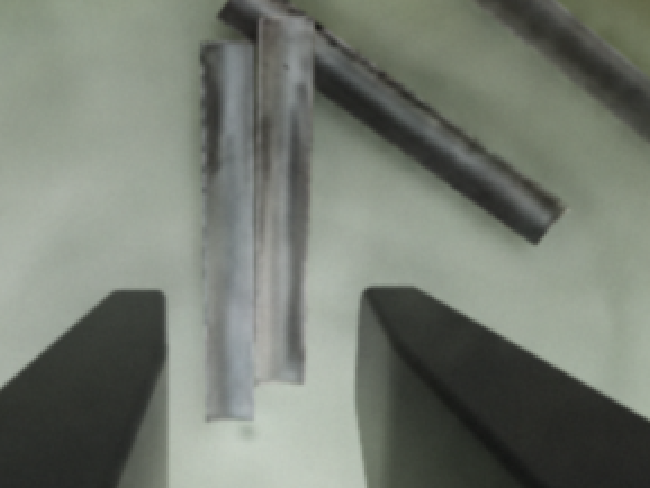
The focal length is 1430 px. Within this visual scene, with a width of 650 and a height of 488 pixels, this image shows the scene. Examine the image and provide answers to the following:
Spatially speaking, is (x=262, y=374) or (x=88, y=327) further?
(x=262, y=374)

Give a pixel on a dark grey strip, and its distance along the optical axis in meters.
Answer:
(529, 214), 0.118 meters

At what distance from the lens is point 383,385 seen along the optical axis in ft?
0.323

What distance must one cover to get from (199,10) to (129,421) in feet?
0.133

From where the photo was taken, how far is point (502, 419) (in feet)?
0.267

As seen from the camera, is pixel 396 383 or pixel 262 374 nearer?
pixel 396 383

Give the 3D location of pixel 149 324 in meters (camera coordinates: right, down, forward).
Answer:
(-0.012, 0.006, 0.097)

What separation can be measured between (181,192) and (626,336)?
4.1 cm

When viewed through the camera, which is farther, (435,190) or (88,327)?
(435,190)

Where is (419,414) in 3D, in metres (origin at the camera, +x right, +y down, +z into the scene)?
(0.006, 0.011, 0.090)

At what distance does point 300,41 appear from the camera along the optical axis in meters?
0.109

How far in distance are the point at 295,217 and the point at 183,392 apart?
1.9cm

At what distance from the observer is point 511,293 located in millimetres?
123

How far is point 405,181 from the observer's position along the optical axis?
0.384ft

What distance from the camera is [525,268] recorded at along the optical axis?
0.122 metres

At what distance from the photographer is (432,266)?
0.396 ft

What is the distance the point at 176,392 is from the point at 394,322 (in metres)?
0.031

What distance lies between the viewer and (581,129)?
117mm
